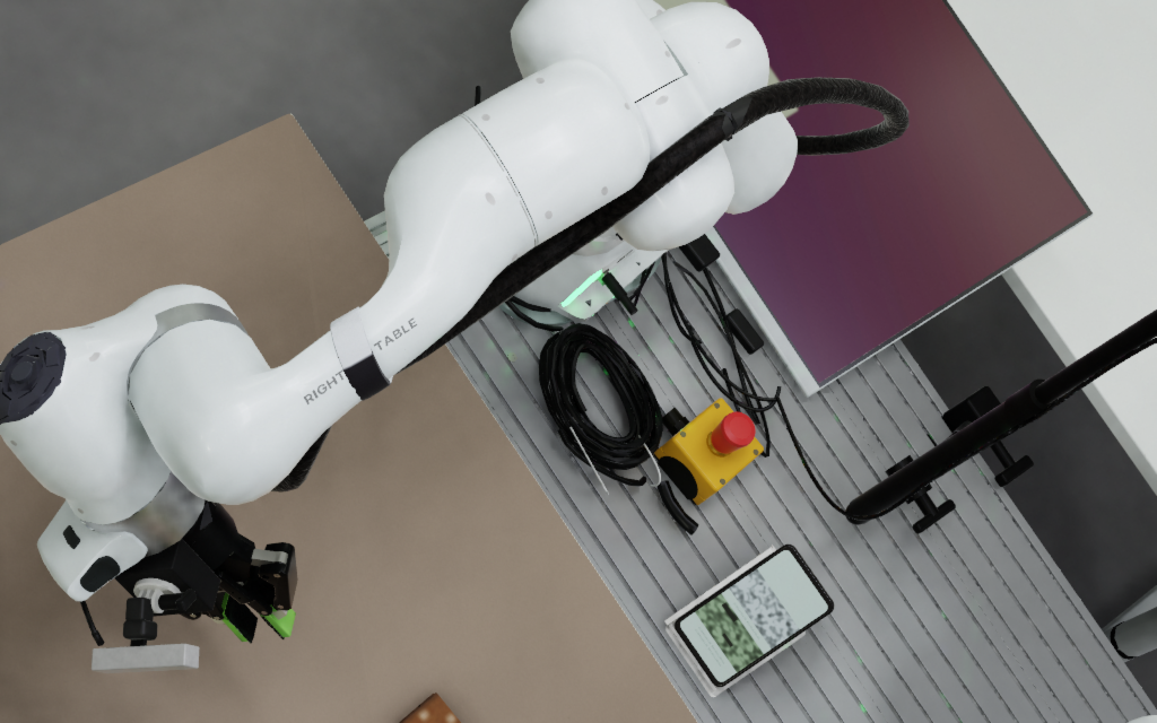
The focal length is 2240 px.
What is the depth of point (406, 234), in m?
1.558
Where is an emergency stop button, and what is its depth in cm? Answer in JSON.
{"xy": [688, 453], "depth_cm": 226.4}
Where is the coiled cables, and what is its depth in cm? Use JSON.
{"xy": [633, 428], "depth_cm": 227.3}
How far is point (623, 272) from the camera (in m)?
2.349
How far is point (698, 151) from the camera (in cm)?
166.6
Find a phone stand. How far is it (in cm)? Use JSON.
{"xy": [705, 679], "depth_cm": 223.1}
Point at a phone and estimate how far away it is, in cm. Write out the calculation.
Location: (772, 612)
Endpoints: (694, 657), (814, 574)
Size in the image = √((814 − 694)² + (657 − 574)²) = 146 px
Actual size ≈ 14.6 cm
Distance = focal length × actual size / size in the image = 2240 × 14.6 / 146 = 224.0 cm
